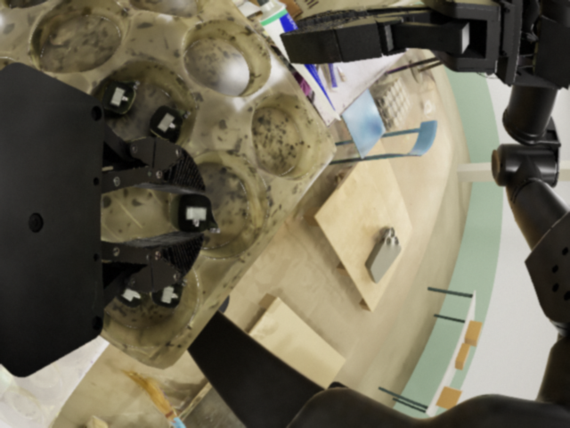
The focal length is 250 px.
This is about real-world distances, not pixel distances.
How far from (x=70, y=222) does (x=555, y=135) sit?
54.4cm

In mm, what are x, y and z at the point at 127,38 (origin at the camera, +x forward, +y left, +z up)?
(164, 150, 167)

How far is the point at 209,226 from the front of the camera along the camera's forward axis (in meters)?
0.189

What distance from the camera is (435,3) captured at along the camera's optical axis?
0.351 ft

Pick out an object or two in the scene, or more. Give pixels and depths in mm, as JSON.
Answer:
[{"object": "small black component", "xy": [163, 123], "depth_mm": 204}, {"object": "blue metal chair", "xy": [365, 113], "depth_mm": 1272}]

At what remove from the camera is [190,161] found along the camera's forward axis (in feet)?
0.524

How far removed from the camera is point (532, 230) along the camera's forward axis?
0.203 metres

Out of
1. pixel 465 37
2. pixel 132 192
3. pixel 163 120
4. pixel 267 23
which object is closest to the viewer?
pixel 465 37

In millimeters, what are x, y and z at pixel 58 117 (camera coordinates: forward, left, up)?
(45, 63, 27)

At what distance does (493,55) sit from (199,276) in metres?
0.308

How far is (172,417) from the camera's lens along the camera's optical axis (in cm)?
87.2

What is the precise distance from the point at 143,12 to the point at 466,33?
0.289m

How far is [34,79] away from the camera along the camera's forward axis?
0.034m

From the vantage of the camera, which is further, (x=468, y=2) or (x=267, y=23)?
(x=267, y=23)

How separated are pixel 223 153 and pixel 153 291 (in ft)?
0.530

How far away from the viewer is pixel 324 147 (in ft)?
1.053

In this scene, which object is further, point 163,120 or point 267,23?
point 163,120

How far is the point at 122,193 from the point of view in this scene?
17.8 cm
